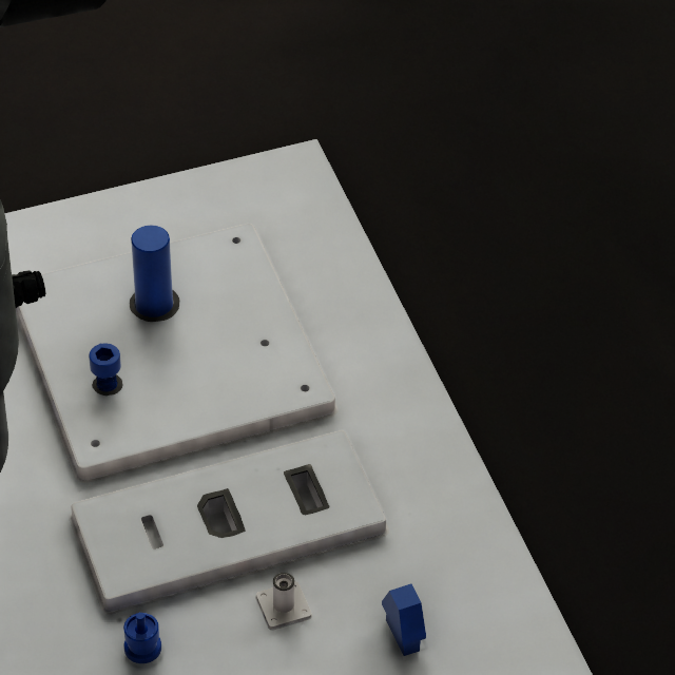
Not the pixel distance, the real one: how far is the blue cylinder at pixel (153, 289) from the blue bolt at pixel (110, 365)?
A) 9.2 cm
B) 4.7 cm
B)
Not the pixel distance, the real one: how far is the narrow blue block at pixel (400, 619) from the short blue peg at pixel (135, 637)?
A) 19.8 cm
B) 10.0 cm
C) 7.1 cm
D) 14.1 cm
B)
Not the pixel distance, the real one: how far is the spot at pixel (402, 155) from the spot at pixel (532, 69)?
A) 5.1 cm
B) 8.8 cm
B)
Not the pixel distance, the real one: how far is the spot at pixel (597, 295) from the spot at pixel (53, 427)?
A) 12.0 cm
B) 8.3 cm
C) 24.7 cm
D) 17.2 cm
C)
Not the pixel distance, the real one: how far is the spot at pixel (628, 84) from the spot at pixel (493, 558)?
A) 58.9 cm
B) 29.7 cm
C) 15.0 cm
B)
